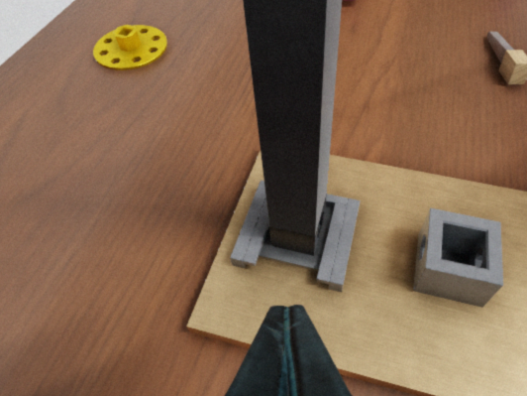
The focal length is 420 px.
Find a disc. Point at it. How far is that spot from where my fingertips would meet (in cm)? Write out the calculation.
Where the fingertips would meet: pixel (287, 328), depth ~ 9.4 cm
Disc: pixel (134, 42), depth ~ 38.9 cm
Forward = object depth - fingertip depth = 38.9 - 9.4 = 29.5 cm
Right of the fingertips ~ -14.7 cm
Down from the fingertips ~ -15.9 cm
Distance = sqrt(forward**2 + right**2 + down**2) = sqrt(29.5**2 + (-14.7)**2 + (-15.9)**2) = 36.6 cm
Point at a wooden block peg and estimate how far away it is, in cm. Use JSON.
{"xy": [513, 62], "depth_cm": 34.6}
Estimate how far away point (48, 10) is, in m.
0.429
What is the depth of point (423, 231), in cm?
24.2
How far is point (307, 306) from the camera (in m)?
0.232
